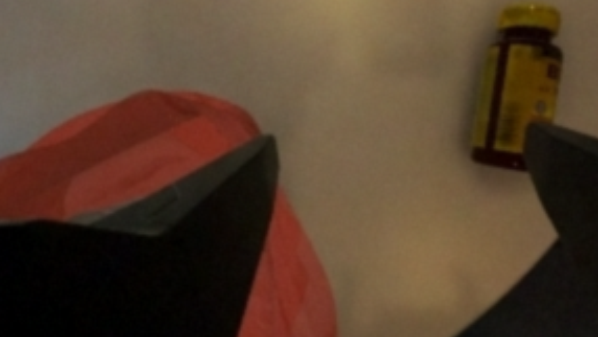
tool tip to the brown bottle at x=509, y=91, distance please Something like 0.183 meters.
